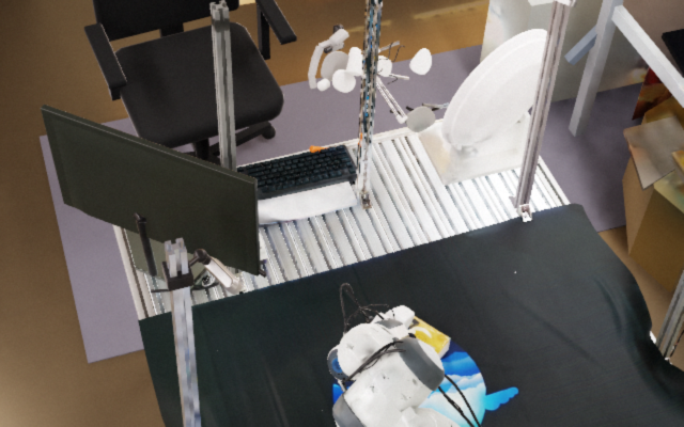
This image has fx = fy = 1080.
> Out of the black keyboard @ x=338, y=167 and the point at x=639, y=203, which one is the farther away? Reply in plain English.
The point at x=639, y=203 is farther.
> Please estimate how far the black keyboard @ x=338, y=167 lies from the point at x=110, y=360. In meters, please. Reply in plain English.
Looks like 1.06 m.
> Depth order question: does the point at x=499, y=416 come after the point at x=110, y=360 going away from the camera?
no
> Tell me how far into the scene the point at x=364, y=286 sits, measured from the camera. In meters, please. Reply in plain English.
Somewhere near 2.75 m.
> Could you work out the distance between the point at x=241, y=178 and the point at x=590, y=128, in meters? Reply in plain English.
About 2.22 m apart.
